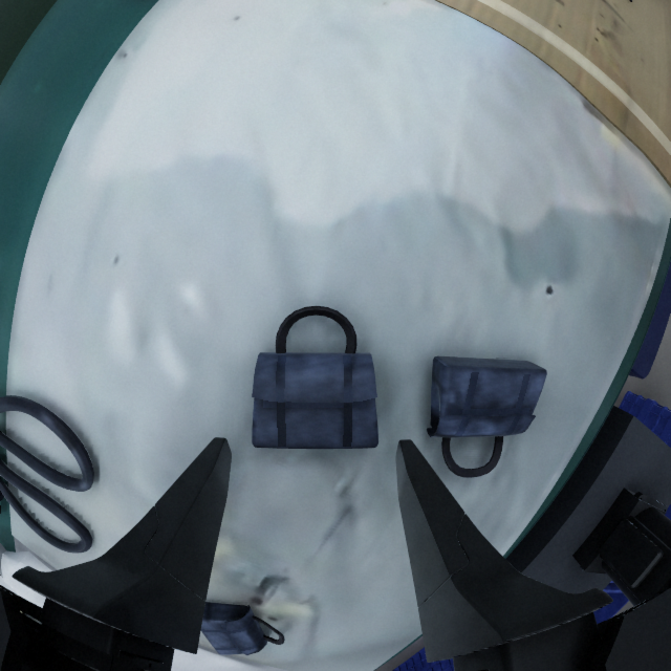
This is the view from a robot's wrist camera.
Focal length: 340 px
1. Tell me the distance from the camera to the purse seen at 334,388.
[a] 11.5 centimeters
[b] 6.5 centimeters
a
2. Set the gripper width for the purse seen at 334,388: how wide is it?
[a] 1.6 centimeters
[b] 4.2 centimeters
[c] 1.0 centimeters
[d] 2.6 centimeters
b
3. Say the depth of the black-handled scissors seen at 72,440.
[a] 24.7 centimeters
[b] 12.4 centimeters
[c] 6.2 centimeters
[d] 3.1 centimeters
b
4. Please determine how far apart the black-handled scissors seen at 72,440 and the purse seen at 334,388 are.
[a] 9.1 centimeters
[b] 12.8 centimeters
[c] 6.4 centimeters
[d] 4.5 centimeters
b
